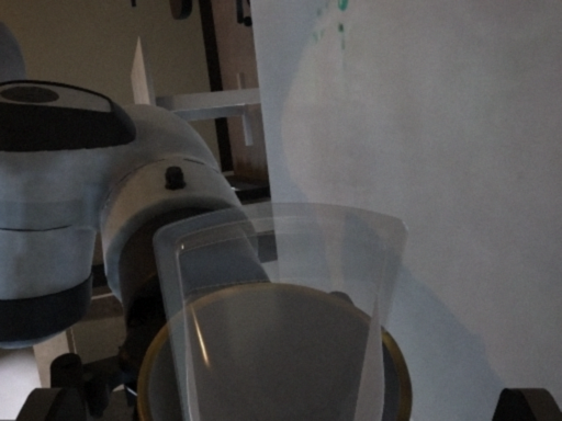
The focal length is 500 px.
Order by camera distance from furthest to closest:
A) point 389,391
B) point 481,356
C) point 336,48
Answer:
point 336,48
point 481,356
point 389,391

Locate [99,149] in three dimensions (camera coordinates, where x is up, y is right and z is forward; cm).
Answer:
(3.7, -10.9, 30.2)

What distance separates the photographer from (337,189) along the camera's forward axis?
0.46 m

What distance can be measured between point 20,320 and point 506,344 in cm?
29.7

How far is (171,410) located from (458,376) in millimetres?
234

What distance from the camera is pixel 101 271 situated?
1.32 meters

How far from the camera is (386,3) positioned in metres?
0.34

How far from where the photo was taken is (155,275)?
230mm

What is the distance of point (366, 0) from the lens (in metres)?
0.36

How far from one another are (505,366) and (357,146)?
0.20 meters

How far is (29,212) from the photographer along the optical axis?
0.29 metres

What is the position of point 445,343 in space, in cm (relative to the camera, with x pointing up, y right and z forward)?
(-8.9, 10.9, 33.5)

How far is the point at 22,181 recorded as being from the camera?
28.4 cm

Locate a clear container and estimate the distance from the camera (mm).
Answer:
[290,318], 116 mm

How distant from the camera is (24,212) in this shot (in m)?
0.29

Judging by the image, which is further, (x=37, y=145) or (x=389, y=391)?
(x=37, y=145)

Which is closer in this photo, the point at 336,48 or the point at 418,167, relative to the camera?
the point at 418,167

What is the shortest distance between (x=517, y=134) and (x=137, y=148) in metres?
0.22
